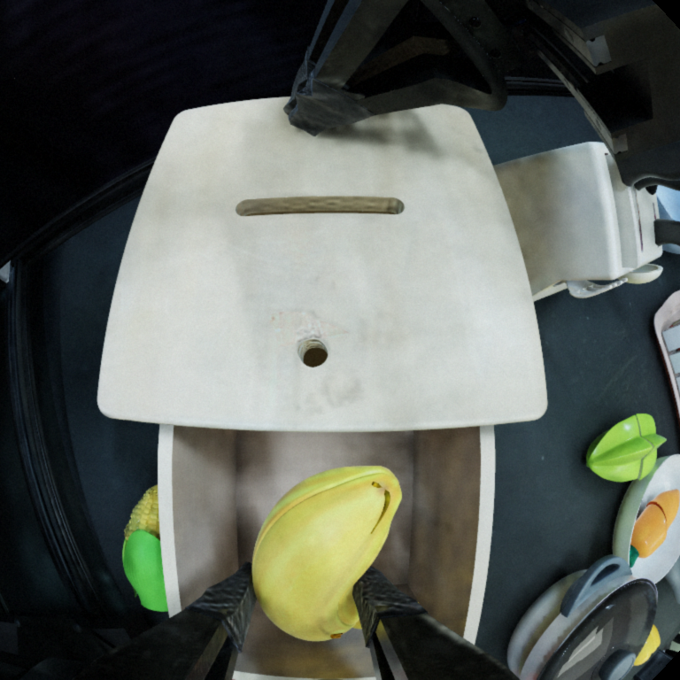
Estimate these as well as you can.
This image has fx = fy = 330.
Estimate the straight-line distance from the gripper tips to the cleaver near (645, 168). (Unit: meters) 0.197
Estimate how much forward motion is left before the fingertips draw even with the green toy vegetable near (614, 447). (Unit: meters) 0.061
Could you tell me the side and height adjustment to line the gripper up with the toy paring knife near (674, 228) (meters)? Positive means right and up. (0.188, 0.131)
How far do I need to slide sideways to line up with the green toy vegetable near (614, 447) (meters)? Count right as positive. 0.210
What move in the plane normal to the approach direction makes the tool tip face the utensil near (580, 291) head-on (meters)? Count right and up as positive. (0.144, 0.090)
What forward advance puts the fingertips level with the utensil near (580, 291) (meters)? 0.066
How much further along its pointing direction must the tool tip go to reach the level of the toy paring knife near (674, 228) (meters)? 0.029
